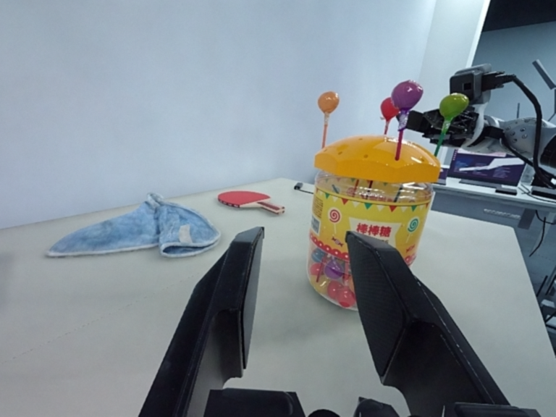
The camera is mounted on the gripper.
The estimated depth of the purple lollipop seen at 405,99 from the camera is 0.22 metres.
From the viewpoint of this photo, the green lollipop seen at 455,108 is 0.26 metres away.
From where the picture was taken, the orange lollipop seen at 324,100 is about 0.30 metres away.
